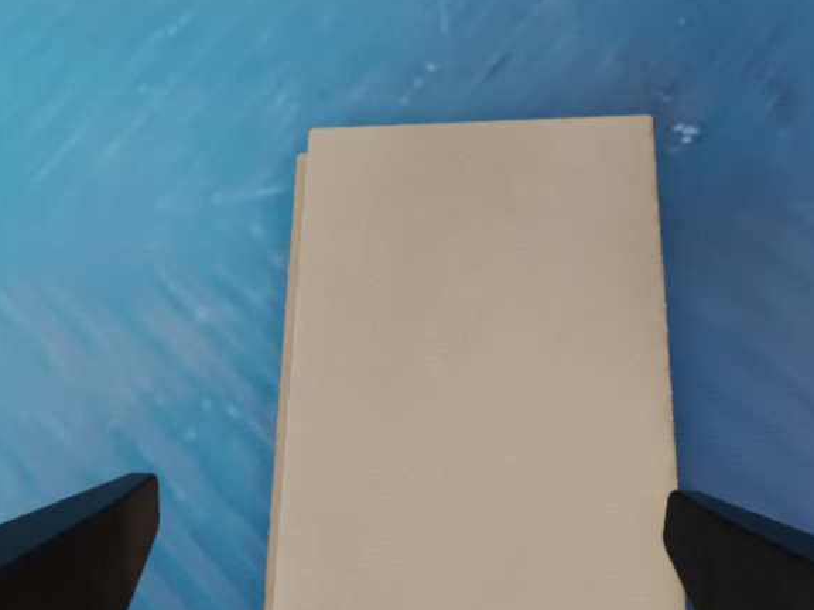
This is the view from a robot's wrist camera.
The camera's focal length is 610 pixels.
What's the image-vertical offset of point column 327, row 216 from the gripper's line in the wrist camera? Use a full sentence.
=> In the end effector frame, the vertical misalignment between the approach axis and point column 327, row 216 is 46 mm up.
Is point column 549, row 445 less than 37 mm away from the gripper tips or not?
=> no
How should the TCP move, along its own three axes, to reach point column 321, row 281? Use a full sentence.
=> Your fingertips get to point column 321, row 281 if you move the hand 23 mm to the left, 27 mm up and 93 mm forward.
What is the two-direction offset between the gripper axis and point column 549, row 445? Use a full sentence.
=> The alignment correction needed for point column 549, row 445 in the gripper's frame is 43 mm to the right and 16 mm down.
